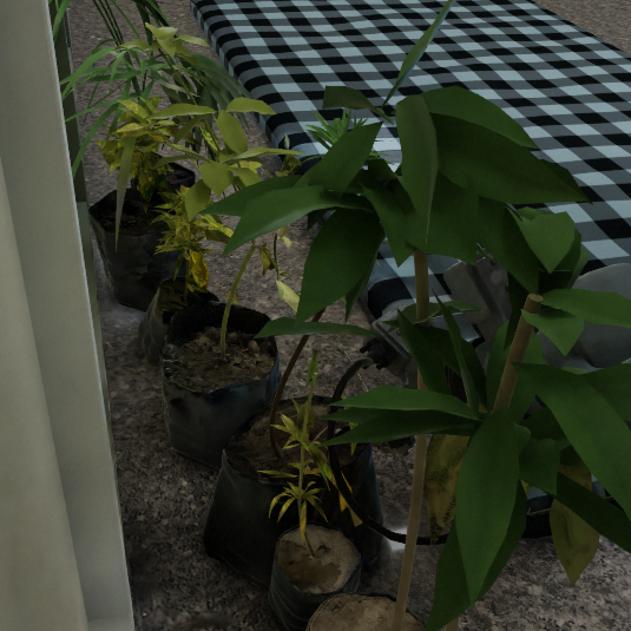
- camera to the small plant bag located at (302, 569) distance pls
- 716mm
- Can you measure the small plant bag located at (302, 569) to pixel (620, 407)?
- 420mm
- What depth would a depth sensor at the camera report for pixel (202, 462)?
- 918mm
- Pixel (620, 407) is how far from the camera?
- 355mm
